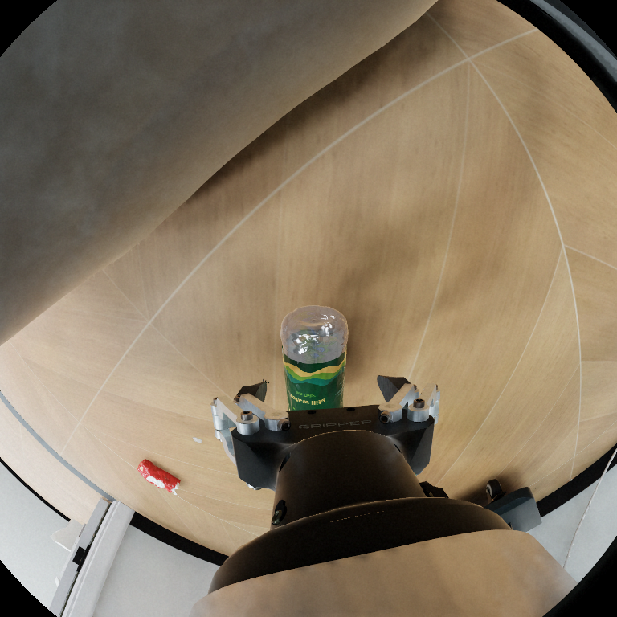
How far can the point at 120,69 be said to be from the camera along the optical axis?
26 millimetres

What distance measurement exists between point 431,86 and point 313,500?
258mm

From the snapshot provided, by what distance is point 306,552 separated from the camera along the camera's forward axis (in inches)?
1.10

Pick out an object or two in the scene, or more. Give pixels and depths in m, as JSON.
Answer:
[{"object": "red snack wrapper", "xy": [151, 477], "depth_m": 0.391}, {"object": "clear plastic bottle", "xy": [324, 331], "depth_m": 0.197}]

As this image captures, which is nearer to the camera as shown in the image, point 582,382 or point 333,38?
point 333,38

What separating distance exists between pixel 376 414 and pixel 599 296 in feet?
1.16

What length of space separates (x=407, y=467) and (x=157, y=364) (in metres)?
0.30

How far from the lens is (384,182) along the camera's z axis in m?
0.19

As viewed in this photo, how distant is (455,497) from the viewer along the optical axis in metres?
0.41

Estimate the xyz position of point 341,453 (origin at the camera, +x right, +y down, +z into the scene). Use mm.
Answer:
(10, 42, 71)

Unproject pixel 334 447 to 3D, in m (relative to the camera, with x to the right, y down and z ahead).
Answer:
(0.008, 0.042, 0.075)

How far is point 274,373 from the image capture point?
0.28m

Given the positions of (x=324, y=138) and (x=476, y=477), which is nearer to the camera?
(x=324, y=138)

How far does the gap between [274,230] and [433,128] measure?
6.08 inches

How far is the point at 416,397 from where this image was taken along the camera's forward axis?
0.15 meters

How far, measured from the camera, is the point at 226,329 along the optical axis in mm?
259

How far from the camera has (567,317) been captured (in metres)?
0.22

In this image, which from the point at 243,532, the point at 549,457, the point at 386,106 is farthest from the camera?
the point at 243,532
